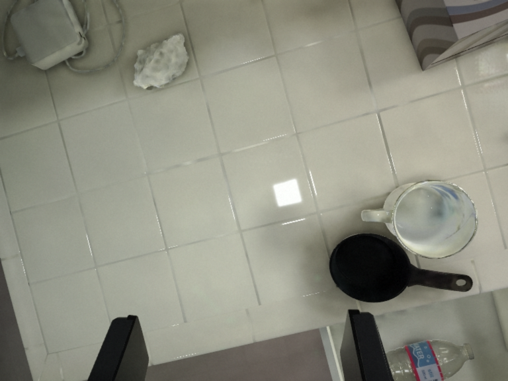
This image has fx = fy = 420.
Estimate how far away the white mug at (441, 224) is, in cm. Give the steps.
Actual size ≈ 10.7 cm
Edges: (392, 191), (470, 243)
Size in pixels = √((470 − 392)² + (243 − 191)²) = 94 px
Depth = focal length × actual size / size in pixels = 420 × 10.7 / 94 = 47.8 cm
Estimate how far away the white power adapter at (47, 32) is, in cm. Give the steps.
Actual size ≈ 10.0 cm
Edges: (15, 49), (76, 17)
Size in pixels = √((76 − 15)² + (49 − 17)²) = 69 px
Depth = focal length × actual size / size in pixels = 420 × 10.0 / 69 = 60.9 cm
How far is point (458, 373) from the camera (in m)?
0.733
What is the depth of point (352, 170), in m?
0.569
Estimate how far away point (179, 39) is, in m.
0.567
